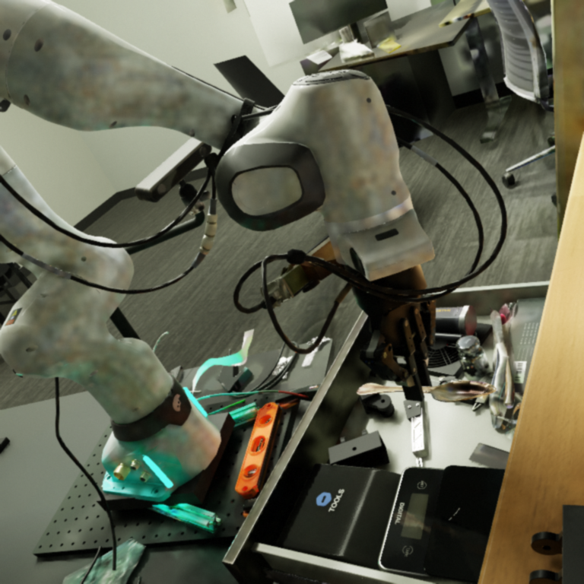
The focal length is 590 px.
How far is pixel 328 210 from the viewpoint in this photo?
559 millimetres

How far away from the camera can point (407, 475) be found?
28.47 inches

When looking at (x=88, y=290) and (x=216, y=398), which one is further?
(x=216, y=398)

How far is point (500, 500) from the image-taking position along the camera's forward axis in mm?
522

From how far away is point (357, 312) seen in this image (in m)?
2.640

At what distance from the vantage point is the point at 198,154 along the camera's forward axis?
1073 mm

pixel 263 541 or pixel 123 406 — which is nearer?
pixel 263 541

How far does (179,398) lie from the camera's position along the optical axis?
3.013 ft

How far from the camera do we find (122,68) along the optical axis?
1.895 feet

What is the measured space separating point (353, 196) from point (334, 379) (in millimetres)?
420

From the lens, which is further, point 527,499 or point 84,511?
point 84,511

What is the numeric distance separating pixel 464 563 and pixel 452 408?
27.6 cm

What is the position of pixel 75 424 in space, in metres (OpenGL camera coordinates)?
(-0.493, -0.302, -1.335)

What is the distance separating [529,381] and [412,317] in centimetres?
14.1

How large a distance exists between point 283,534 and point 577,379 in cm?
40.2

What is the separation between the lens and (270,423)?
1011 mm

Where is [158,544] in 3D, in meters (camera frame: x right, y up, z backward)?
(-0.209, -0.395, -0.918)
